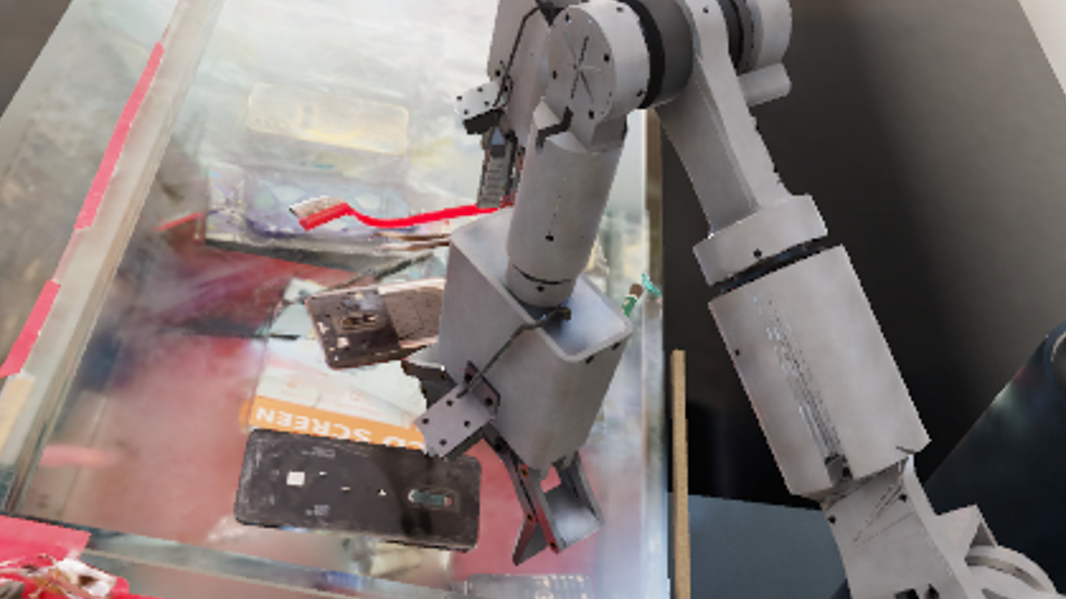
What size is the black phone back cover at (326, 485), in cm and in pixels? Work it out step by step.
Actual span ~ 16.0 cm
Endpoints: (241, 475), (479, 505)
Apparent span = sqrt((479 - 241)**2 + (505 - 475)**2) = 240 px
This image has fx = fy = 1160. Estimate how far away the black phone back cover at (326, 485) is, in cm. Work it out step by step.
Distance from the camera = focal length * actual span / apparent span = 1160 * 16.0 / 240 = 77.3 cm
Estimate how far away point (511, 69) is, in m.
0.813
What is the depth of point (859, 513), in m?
0.453
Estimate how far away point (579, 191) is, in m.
0.487
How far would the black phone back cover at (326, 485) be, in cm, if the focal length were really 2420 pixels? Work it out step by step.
Distance from the camera = focal length * actual span / apparent span = 2420 * 16.0 / 240 = 161.3 cm
